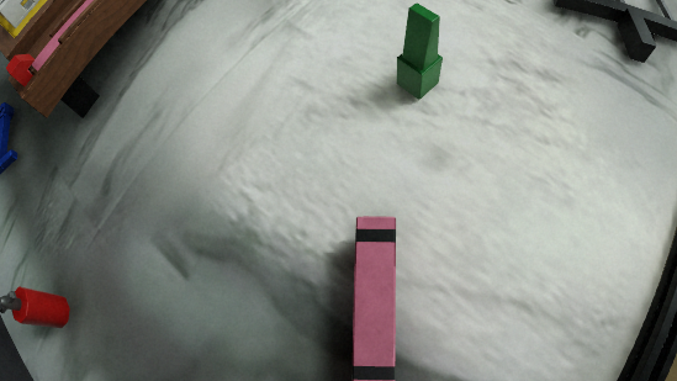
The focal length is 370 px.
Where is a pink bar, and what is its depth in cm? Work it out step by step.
Pixel: (369, 345)
Edges: (352, 358), (394, 359)
Apparent size = sqrt((394 - 352)^2 + (359 - 358)^2) = 42 px
Actual size: about 1.7 cm
Depth = focal length * actual size / apparent size = 370 * 1.7 / 42 = 15.0 cm
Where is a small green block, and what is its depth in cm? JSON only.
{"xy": [428, 63], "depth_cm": 19.8}
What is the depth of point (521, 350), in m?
0.176
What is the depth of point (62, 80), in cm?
16.0
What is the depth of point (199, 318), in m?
0.181
